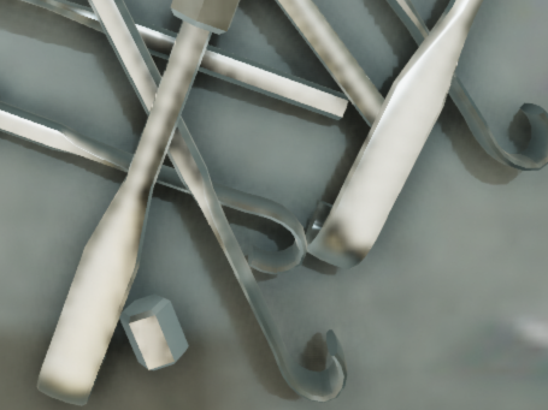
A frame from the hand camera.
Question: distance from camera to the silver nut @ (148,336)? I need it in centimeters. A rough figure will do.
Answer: About 14 centimeters from the camera.

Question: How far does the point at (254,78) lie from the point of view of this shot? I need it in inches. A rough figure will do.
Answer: I'd estimate 5 inches.

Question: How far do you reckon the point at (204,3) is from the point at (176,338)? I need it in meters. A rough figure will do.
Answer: It comes to 0.07 meters.

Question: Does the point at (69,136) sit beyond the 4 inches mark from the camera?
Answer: Yes.

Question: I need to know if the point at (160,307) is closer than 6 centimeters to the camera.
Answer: No.

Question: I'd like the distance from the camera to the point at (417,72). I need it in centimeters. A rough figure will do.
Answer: I'd estimate 13 centimeters.

